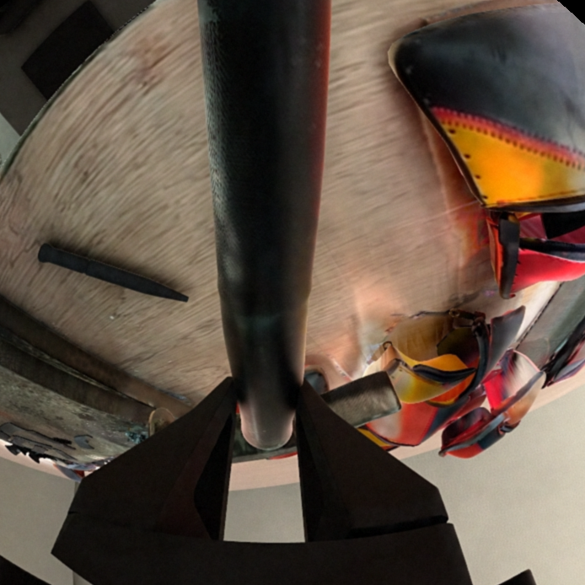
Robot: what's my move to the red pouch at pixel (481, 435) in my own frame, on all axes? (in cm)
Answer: 19.1 centimetres to the right, 11.5 centimetres down and 4.9 centimetres forward, gripper frame.
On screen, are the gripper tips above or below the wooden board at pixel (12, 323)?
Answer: The gripper tips appear below the wooden board at pixel (12, 323) in the picture.
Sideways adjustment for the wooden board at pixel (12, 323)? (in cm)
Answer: It comes to 15.3 centimetres to the left.
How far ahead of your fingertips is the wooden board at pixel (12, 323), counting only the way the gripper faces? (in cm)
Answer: 2.3 centimetres more.
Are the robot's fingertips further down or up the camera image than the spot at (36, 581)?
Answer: The robot's fingertips are further up in the camera image.
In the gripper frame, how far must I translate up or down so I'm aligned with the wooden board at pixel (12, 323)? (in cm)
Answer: I'd say 2.1 centimetres up.
